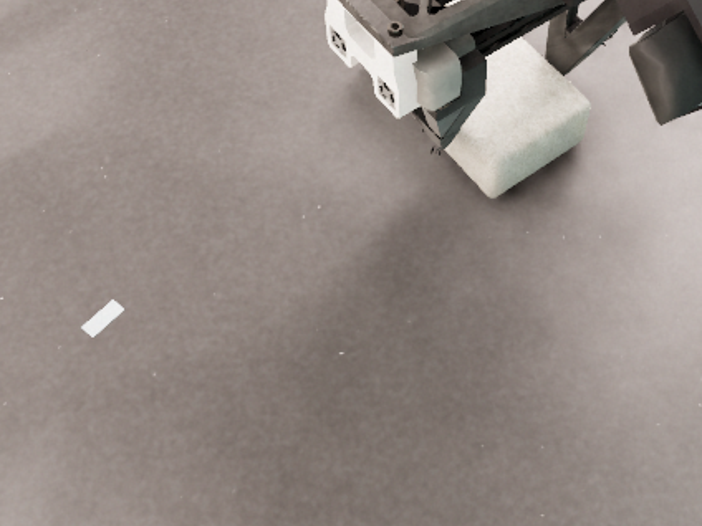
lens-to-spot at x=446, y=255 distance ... 43.3 cm
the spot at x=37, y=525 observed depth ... 39.0 cm
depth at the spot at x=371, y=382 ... 40.7 cm
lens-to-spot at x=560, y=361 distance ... 40.5 cm
